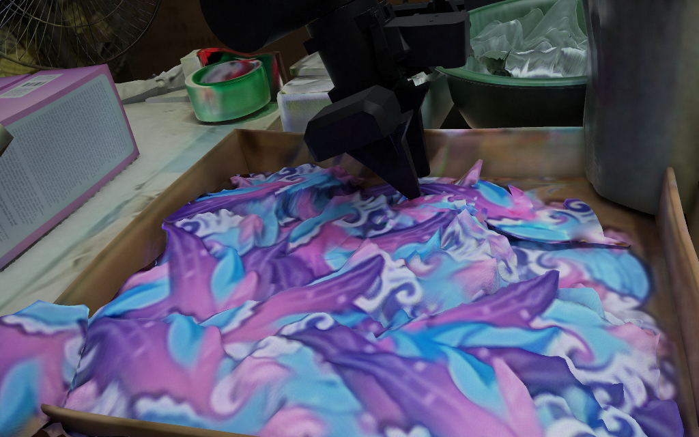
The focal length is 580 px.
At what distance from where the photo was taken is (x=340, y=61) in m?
0.426

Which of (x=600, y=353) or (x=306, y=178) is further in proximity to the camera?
(x=306, y=178)

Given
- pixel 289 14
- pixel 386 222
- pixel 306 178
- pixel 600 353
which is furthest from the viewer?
pixel 306 178

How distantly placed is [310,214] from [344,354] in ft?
0.646

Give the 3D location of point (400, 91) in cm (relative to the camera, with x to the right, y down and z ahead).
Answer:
(4.2, -10.6, 48.1)

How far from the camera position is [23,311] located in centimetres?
33.9

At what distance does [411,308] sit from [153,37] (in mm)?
1590

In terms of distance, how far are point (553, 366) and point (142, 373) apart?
219 mm

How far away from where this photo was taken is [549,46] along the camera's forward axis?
0.537 metres

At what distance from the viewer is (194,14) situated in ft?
5.346

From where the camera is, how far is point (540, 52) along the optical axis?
527 millimetres

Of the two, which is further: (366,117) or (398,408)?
(366,117)

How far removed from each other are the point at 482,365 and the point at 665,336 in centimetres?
11.3

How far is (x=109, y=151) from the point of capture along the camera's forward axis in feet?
2.170

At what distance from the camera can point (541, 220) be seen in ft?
1.421

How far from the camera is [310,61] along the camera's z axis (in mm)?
676

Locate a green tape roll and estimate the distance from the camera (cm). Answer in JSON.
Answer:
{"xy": [230, 82], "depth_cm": 73.5}

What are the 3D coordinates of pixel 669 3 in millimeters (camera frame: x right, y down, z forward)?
(184, -124, 333)
